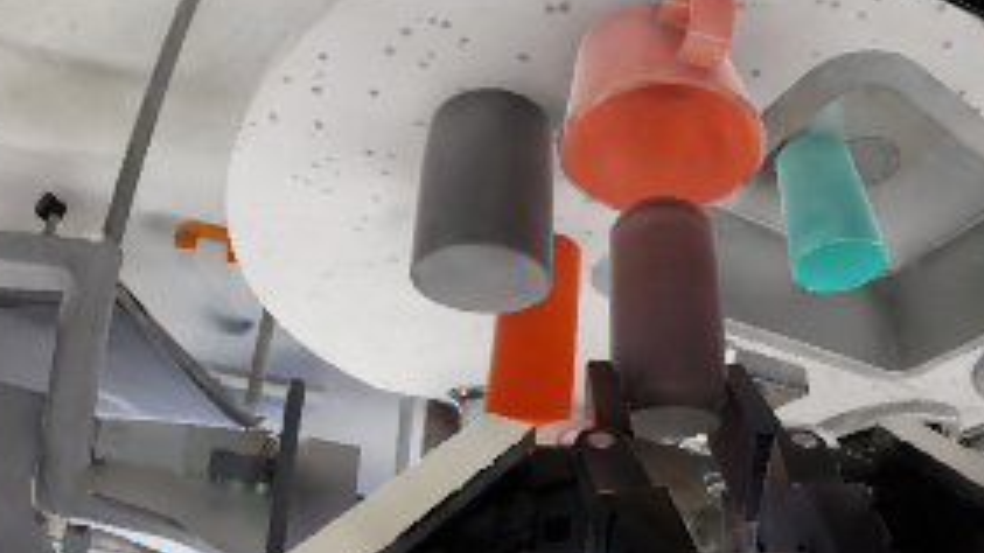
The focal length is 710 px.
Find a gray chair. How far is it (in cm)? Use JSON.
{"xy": [8, 365], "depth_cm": 81.4}
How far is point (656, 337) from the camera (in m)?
0.150
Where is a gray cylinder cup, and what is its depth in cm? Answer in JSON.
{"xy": [470, 169], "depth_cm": 20.5}
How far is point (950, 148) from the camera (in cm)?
30.9
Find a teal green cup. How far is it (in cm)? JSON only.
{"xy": [814, 201], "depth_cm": 29.9}
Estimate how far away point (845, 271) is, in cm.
32.5
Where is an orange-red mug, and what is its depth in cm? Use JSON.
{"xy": [705, 134], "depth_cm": 20.7}
